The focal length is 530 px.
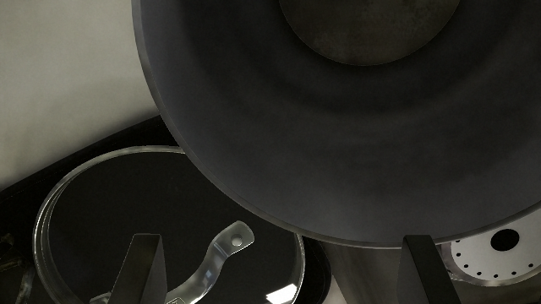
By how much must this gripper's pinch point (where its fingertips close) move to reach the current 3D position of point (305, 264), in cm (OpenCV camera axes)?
(2.0, 4.6, 19.3)

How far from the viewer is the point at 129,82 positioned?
294 millimetres

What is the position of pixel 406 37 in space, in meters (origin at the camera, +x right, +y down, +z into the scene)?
(0.060, -0.051, 0.236)

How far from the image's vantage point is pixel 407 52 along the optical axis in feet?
0.788

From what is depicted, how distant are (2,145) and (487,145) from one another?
0.265 m

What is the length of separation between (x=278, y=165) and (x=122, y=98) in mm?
121

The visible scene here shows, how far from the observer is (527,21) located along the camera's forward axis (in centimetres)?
23.3

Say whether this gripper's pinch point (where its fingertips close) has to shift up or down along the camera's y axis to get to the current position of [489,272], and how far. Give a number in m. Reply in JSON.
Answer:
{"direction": "down", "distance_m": 0.052}

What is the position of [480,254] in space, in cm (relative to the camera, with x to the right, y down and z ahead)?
(13.6, 6.6, 34.3)

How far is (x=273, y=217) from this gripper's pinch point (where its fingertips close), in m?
0.036

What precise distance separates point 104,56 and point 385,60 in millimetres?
149

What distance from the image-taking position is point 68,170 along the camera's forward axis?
0.315 m

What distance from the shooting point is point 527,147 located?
20.6cm

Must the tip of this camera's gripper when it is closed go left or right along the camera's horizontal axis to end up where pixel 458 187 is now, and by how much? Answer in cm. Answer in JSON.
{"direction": "right", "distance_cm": 7.2}

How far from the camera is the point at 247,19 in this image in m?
0.239

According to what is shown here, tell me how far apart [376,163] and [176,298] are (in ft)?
0.444

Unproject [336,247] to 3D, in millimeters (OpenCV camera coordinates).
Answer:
(44, 64, 352)

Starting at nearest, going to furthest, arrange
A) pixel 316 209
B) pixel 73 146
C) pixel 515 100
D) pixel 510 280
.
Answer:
pixel 316 209, pixel 515 100, pixel 73 146, pixel 510 280

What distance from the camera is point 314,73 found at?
25.1cm

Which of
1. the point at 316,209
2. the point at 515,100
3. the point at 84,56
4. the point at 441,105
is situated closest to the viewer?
the point at 316,209

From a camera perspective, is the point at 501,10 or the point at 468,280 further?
the point at 468,280

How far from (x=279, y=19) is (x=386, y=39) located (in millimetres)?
49

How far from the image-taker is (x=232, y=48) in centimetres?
24.3

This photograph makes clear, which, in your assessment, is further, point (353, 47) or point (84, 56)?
point (84, 56)

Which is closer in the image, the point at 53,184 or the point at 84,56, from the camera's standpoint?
the point at 84,56

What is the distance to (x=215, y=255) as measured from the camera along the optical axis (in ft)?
1.008

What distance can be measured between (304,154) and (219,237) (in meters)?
0.095
